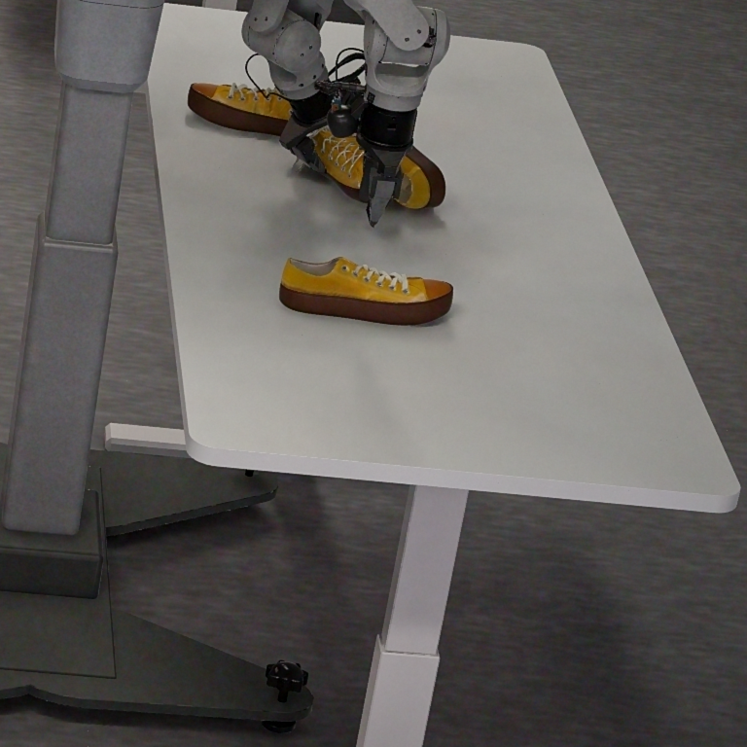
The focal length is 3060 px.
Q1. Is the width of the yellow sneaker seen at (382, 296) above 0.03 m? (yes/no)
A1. Yes.

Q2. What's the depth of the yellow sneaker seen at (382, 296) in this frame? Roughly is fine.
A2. Roughly 4.1 m.

